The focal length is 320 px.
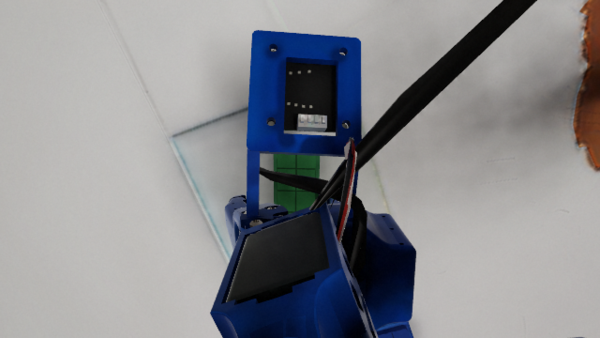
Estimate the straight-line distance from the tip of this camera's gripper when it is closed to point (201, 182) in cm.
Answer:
8.5

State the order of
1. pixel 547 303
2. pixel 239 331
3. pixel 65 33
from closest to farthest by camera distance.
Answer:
pixel 239 331 < pixel 65 33 < pixel 547 303

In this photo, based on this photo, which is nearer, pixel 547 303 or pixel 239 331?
pixel 239 331

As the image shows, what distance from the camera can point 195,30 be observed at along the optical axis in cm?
21.3

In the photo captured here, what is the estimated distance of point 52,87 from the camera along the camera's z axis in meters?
0.23

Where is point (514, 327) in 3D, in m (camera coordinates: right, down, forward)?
(0.185, 0.136, 0.274)

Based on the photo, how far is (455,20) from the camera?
20.6 centimetres

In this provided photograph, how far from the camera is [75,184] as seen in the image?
249 millimetres

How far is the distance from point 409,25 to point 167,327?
0.31m

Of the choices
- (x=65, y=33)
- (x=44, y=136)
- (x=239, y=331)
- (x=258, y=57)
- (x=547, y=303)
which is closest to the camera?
(x=239, y=331)

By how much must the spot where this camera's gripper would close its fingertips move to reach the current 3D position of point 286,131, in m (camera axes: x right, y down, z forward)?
(-0.011, -0.046, 0.020)

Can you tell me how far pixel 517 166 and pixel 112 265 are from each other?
0.33 metres

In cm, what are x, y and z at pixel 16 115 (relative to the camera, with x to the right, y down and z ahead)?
(-20.9, -3.9, 23.4)

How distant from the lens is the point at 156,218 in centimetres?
25.5

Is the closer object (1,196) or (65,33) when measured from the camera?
(65,33)

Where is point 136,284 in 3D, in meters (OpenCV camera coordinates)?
(-0.141, 0.100, 0.275)

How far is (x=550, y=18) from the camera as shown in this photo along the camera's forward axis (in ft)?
0.67

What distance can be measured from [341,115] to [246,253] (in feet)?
0.21

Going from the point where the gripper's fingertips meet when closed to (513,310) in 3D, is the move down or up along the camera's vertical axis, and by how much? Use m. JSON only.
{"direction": "down", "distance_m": 0.100}

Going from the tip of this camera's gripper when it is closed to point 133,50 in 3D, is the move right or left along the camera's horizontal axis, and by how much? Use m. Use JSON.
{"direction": "left", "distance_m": 0.115}

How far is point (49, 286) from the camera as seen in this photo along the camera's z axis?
0.28m

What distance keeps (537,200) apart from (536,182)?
15mm

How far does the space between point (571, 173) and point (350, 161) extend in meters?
0.23

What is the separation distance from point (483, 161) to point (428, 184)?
0.136ft

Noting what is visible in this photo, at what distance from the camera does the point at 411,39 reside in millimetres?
210

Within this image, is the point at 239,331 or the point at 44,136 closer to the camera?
the point at 239,331

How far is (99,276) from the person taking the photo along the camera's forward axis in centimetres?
27.3
